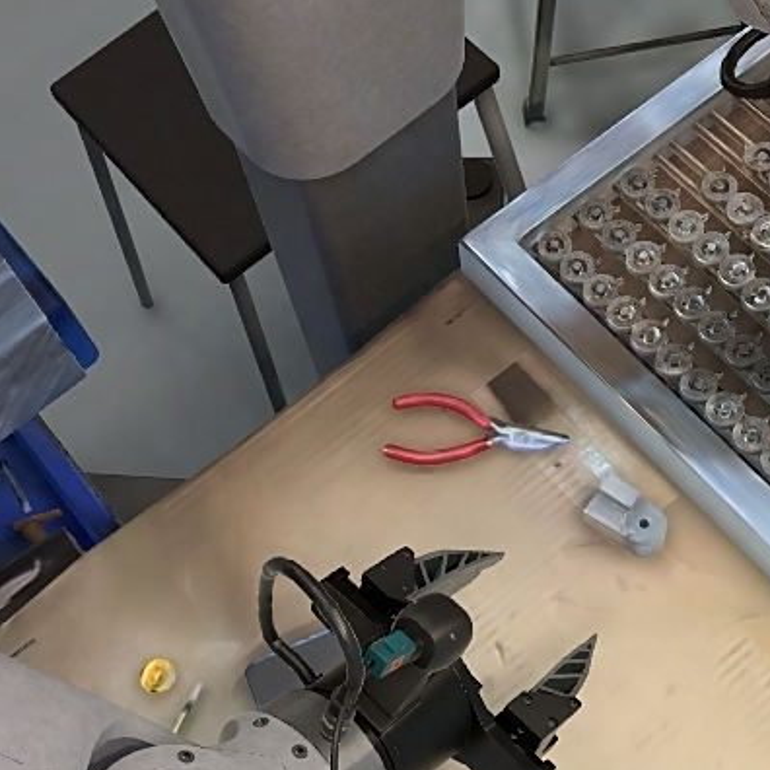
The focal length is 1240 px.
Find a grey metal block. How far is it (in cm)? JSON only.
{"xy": [638, 535], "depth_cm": 71.0}
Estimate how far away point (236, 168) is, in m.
1.268
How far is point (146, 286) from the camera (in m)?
1.725
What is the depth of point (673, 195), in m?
0.779
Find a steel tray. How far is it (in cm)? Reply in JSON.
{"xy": [683, 117], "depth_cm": 78.8}
